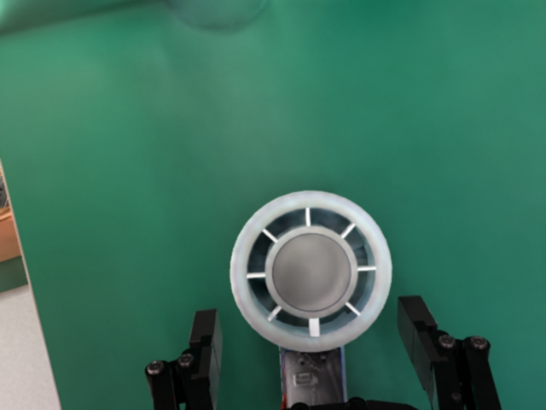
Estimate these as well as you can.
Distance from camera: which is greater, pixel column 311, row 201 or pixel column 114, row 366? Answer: Pixel column 114, row 366
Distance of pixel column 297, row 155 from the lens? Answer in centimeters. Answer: Approx. 23.2 centimeters
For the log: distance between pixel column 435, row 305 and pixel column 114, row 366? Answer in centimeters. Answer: Approx. 15.8 centimeters
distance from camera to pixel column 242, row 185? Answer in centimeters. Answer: Approx. 23.0 centimeters
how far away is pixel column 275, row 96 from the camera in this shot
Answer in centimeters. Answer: Approx. 23.6 centimeters
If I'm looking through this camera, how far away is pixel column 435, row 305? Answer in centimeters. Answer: Approx. 22.4 centimeters
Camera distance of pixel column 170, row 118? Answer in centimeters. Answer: Approx. 23.4 centimeters
